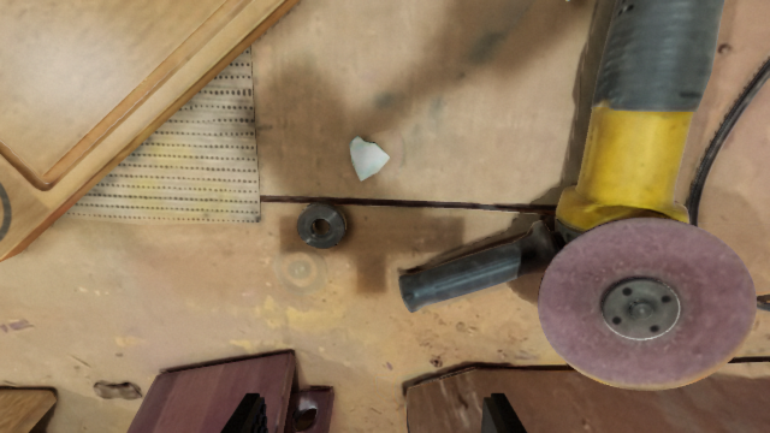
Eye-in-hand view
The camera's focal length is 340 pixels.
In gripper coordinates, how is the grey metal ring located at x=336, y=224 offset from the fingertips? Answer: I'd say 3.7 cm left, 3.0 cm up and 16.3 cm forward.
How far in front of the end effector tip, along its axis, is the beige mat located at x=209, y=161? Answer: Roughly 16.2 cm.
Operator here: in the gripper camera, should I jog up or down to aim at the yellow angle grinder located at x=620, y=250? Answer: Go up to aim at the yellow angle grinder located at x=620, y=250.
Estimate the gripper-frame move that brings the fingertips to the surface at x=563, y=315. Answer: The fingertips will meet the surface at x=563, y=315 after a gripper-frame move of 11.8 cm right, 1.4 cm down and 8.9 cm forward.
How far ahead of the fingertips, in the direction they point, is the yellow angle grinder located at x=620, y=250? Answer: I'd say 8.1 cm.
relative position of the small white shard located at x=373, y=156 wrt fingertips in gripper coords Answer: 0.6 cm left, 8.5 cm up and 15.8 cm forward.
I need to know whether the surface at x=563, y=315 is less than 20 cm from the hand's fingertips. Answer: yep
